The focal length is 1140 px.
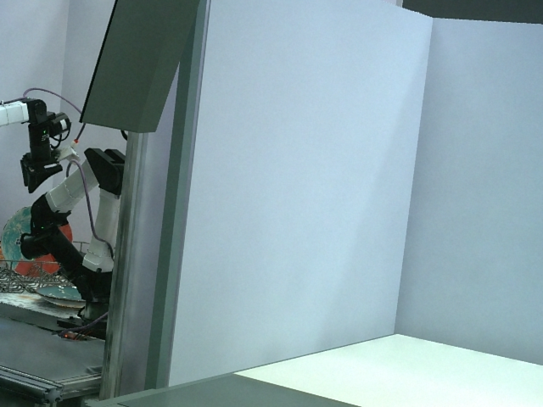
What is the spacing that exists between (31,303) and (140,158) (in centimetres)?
88.4

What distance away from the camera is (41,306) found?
298.7 cm

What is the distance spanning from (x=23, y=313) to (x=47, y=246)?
20.0 cm

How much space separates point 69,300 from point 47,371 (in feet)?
2.102

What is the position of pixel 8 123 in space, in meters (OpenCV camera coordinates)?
(-0.724, -0.221, 3.152)

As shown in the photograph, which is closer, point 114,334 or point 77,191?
point 114,334

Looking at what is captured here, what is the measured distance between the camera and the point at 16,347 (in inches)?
98.52

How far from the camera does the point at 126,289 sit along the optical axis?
7.601ft

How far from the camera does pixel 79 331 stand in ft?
8.947

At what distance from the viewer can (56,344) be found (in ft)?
8.448

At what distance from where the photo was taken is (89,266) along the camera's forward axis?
2709mm

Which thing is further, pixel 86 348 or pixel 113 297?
pixel 86 348

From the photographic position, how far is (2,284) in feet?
10.459

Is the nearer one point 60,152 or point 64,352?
point 64,352

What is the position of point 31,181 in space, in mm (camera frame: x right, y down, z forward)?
(-692, -62, 3301)

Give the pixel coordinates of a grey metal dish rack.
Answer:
(30, 289)

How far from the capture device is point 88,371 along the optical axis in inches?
92.81

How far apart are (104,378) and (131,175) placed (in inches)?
16.39
